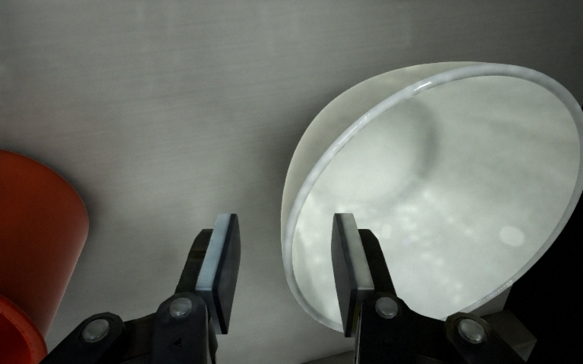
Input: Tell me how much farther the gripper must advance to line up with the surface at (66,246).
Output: Approx. 1.1 cm
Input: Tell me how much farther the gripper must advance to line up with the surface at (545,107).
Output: Approx. 2.3 cm
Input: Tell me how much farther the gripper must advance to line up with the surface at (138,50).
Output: Approx. 5.6 cm
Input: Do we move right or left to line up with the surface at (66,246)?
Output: Left
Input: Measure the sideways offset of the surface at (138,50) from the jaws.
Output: Left: 6.5 cm
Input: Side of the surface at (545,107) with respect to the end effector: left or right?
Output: Right
